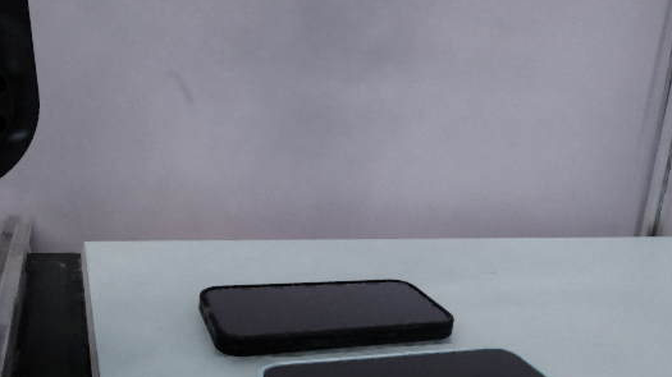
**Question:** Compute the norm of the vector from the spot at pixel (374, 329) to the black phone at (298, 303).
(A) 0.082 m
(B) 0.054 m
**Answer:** (B) 0.054 m

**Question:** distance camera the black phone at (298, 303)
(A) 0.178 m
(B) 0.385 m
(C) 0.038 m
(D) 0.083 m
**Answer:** (B) 0.385 m

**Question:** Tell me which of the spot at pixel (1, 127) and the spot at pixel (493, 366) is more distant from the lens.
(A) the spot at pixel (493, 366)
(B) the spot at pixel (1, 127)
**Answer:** (A) the spot at pixel (493, 366)

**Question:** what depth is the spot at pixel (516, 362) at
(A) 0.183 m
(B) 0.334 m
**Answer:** (B) 0.334 m

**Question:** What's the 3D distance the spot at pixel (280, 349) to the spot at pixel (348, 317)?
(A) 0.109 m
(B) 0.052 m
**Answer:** (B) 0.052 m

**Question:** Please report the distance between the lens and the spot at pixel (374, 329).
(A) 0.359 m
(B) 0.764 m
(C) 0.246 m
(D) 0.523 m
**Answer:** (A) 0.359 m

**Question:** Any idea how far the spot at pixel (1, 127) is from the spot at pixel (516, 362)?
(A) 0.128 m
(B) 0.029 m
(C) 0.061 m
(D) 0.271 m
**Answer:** (D) 0.271 m

